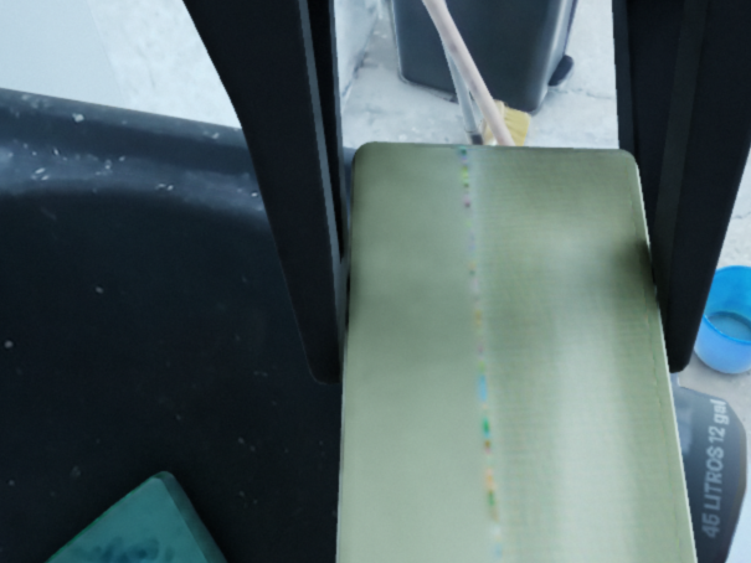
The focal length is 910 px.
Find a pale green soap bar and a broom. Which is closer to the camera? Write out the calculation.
Pale green soap bar: at (509, 450), depth ≈ 9.7 cm
Broom: at (447, 26), depth ≈ 124.3 cm
Compare the depths: 9.7 < 124.3
Closer: pale green soap bar
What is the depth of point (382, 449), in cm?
9.7
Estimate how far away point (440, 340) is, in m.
0.11
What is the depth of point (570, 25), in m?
1.80
